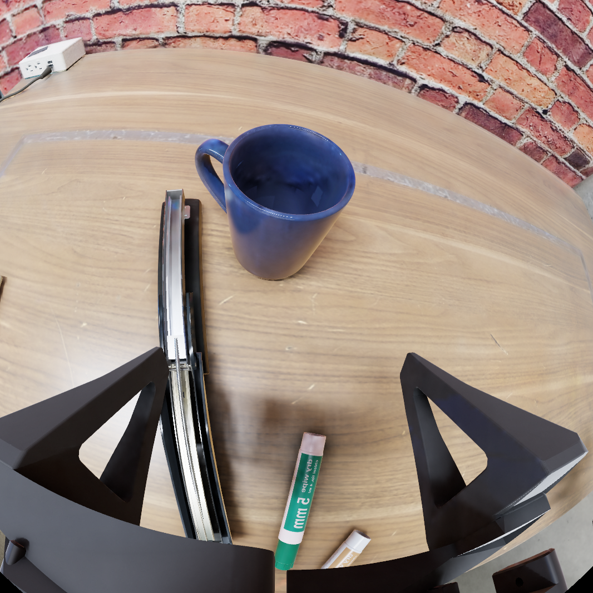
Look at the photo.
Q1. Estimate how far from the lens the point at (x=435, y=162) is.
A1. 350 mm

Q2. Please report the distance between the lens and the black stapler at (x=181, y=353).
A2. 179 mm

Q3. In this image, which is closer: the dark blue cup at (x=290, y=170) or the white power outlet box at (x=55, y=62)?
A3. the dark blue cup

Q4. How far into the scene is the green marker at (x=293, y=534), counting from the camera?
A4. 161 mm

Q5. What distance is the orange marker at (x=346, y=555) from the camera at?
A5. 160 mm

Q6. So how far is the white power outlet box at (x=55, y=62) from the orange marker at (x=346, y=555)?
A6. 809 mm

